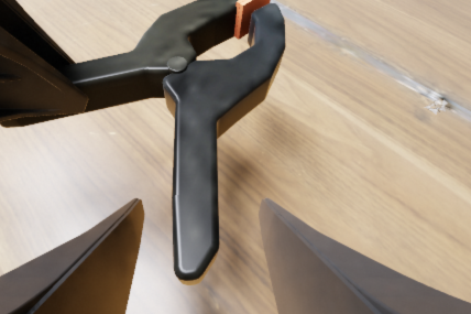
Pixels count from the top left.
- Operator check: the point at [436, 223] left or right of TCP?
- Right
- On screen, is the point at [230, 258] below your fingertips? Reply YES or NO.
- YES
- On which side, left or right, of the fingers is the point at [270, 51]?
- Right
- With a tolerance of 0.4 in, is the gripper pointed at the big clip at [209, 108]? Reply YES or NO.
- NO
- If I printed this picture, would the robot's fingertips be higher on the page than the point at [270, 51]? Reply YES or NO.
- NO
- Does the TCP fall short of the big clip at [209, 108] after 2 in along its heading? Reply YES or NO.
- NO
